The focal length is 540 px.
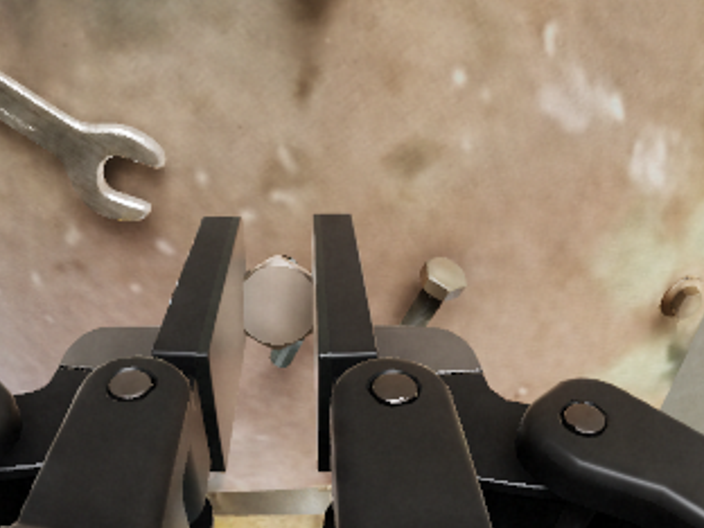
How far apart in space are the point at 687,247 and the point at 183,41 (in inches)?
8.22

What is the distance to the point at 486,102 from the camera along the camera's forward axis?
15.4 centimetres

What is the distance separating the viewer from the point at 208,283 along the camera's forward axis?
0.07 m

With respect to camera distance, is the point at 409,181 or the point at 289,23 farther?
the point at 409,181

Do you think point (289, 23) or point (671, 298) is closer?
point (289, 23)

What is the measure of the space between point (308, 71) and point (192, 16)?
1.42 inches

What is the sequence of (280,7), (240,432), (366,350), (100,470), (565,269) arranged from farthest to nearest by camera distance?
(240,432), (565,269), (280,7), (366,350), (100,470)

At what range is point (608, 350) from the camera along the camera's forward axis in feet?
0.77

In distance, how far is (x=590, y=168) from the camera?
17.1 cm

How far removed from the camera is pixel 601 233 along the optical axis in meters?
0.19

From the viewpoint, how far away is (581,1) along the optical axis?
5.30 inches

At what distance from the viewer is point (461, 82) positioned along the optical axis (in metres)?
0.15

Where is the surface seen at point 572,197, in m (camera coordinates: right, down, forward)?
(0.078, -0.022, 0.178)

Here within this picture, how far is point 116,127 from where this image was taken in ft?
0.47

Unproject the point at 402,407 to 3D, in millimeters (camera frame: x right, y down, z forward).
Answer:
(5, 13, 48)

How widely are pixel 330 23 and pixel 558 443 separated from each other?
0.12 meters

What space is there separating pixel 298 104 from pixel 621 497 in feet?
0.44

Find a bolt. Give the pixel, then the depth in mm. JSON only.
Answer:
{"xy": [283, 294], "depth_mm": 91}
